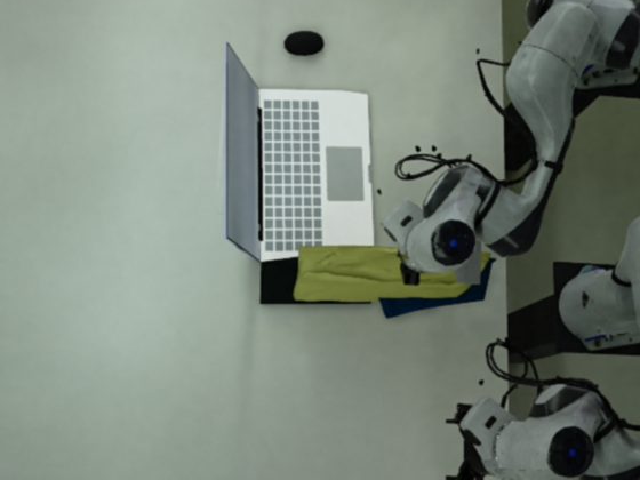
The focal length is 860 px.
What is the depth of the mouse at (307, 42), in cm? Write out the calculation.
Actual span ≈ 9.2 cm
Opposite edges: (283, 42), (324, 42)
Span in pixels = 324 − 283 = 41 px
Distance = focal length × actual span / span in pixels = 860 × 9.2 / 41 = 193.0 cm
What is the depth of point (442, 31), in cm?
203.0
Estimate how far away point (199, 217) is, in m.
1.826
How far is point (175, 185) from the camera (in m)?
1.836
